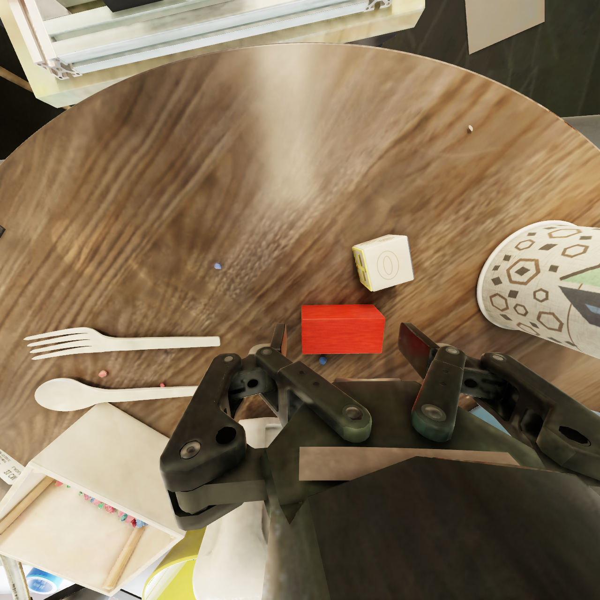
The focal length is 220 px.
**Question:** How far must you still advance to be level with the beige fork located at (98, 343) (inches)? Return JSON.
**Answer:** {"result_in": 0.5}

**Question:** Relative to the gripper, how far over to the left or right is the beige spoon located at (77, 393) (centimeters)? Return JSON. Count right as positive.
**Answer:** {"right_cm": -24.8}

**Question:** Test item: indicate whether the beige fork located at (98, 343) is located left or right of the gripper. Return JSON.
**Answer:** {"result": "left"}

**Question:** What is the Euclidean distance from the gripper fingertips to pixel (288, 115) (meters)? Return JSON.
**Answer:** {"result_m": 0.151}

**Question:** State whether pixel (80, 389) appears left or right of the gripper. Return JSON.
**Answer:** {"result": "left"}

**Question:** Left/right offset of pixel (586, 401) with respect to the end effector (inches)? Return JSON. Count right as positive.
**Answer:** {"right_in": 9.8}

